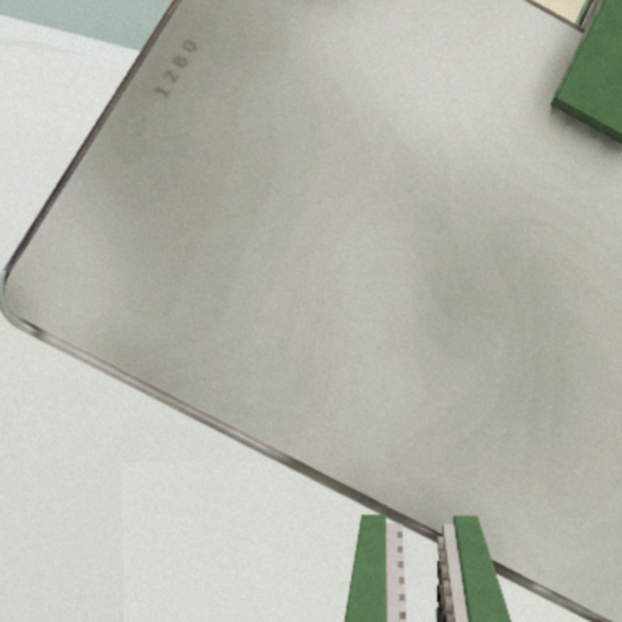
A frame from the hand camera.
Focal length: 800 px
Q: Does the gray tablet at column 558, row 345 sit beyond the 0.1 m mark from the camera?
A. No B. Yes
A: B
Q: From where this photo was taken, how far away is the spot at pixel column 235, row 350?
A. 0.127 m B. 0.255 m C. 0.180 m
A: C
Q: Along the viewing direction, how far away is the spot at pixel column 570, row 513?
A. 0.054 m B. 0.333 m C. 0.182 m D. 0.099 m
A: C
Q: Depth to the spot at pixel column 591, row 477, please.
A. 0.129 m B. 0.183 m
A: B
Q: what's the real distance the spot at pixel column 588, row 30 to the gray tablet at column 558, row 345
A. 0.077 m B. 0.037 m
A: A
Q: Based on this photo, what's the distance between the spot at pixel column 372, row 334 and the spot at pixel column 591, row 477?
A. 0.019 m B. 0.041 m C. 0.028 m D. 0.060 m
A: D
